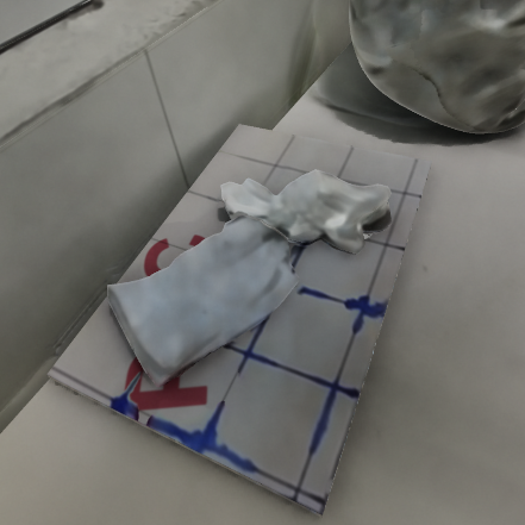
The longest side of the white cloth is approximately 67 millimetres.
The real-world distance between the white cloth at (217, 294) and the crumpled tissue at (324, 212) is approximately 53 millimetres.
